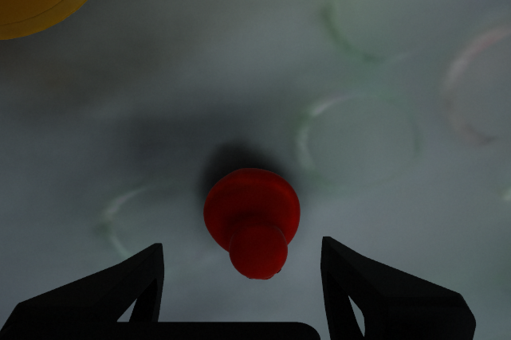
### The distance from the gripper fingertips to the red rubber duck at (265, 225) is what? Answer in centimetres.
5.0 cm.

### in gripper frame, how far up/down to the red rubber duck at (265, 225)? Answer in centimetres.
Down by 1.5 cm.

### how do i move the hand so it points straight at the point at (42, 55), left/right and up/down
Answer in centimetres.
Left by 9.2 cm, up by 5.9 cm.

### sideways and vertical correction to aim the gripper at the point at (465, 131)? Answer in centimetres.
Right by 11.0 cm, up by 2.1 cm.

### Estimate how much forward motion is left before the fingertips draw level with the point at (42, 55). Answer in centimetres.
7.4 cm.

